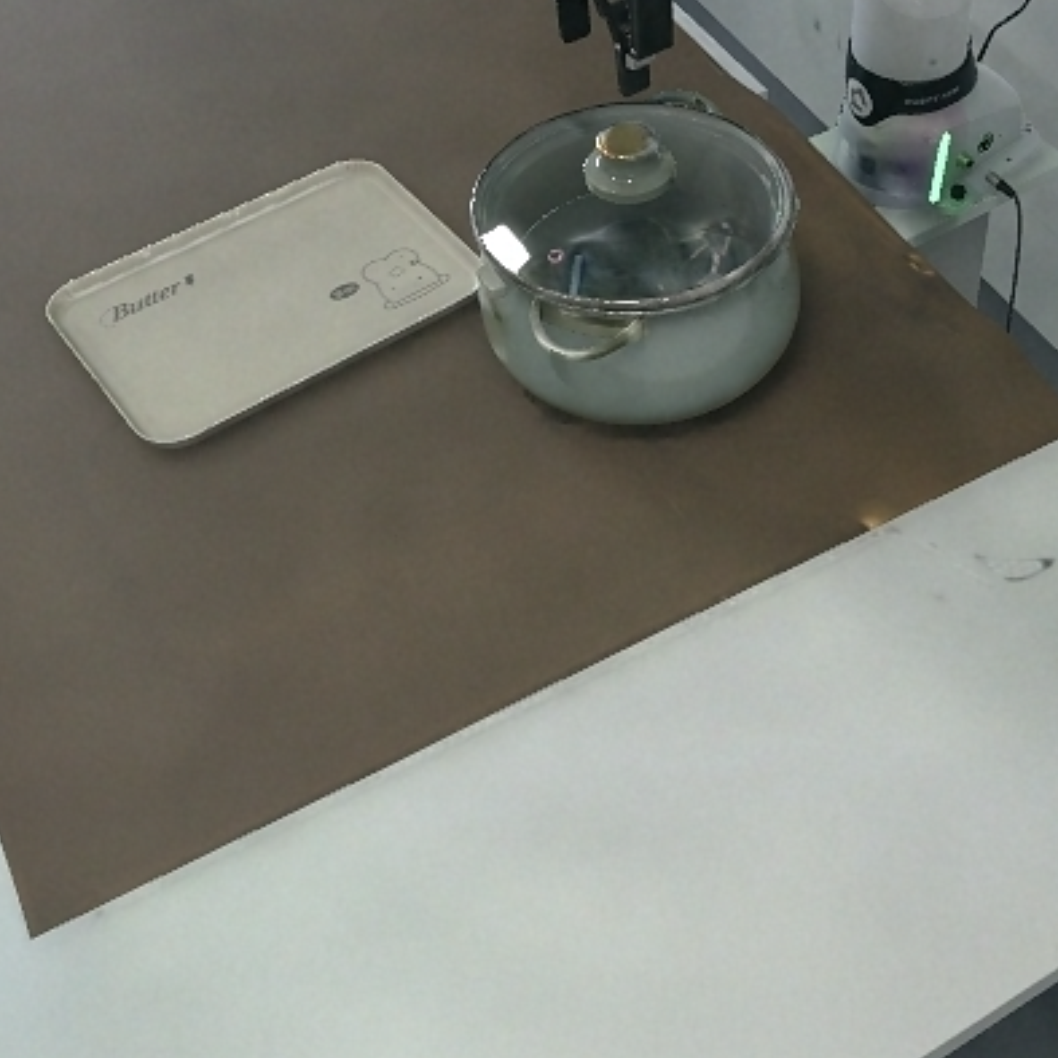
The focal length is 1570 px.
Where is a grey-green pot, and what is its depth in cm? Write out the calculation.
Position in the image: (589, 371)
Edge pixels: (499, 359), (799, 273)
Apparent size = √((799 − 499)² + (359 − 273)²) = 312 px
Real size ≈ 23.4 cm
Distance = focal length × real size / apparent size = 1570 × 23.4 / 312 = 117.8 cm
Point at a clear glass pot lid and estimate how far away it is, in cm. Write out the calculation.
Position in the image: (667, 194)
Edge pixels: (469, 205), (789, 205)
Apparent size = 789 − 469 = 320 px
Real size ≈ 23.5 cm
Distance = focal length × real size / apparent size = 1570 × 23.5 / 320 = 115.3 cm
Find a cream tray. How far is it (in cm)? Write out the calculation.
Position in the image: (299, 280)
Edge pixels: (95, 381), (432, 212)
Apparent size = √((432 − 95)² + (381 − 212)²) = 377 px
Real size ≈ 30.6 cm
Distance = focal length × real size / apparent size = 1570 × 30.6 / 377 = 127.4 cm
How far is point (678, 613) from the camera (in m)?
1.09
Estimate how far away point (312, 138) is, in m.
1.44
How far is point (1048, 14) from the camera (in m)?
2.04
